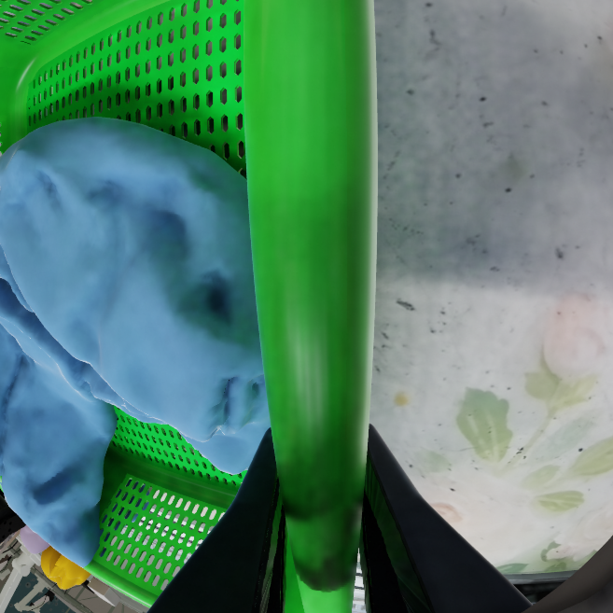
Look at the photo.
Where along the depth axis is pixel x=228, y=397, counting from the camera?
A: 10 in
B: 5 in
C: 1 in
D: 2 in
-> B
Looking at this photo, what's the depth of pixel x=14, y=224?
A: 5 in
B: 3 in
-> A
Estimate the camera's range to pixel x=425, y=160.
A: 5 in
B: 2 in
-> A
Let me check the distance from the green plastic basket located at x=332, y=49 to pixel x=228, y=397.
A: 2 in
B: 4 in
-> B
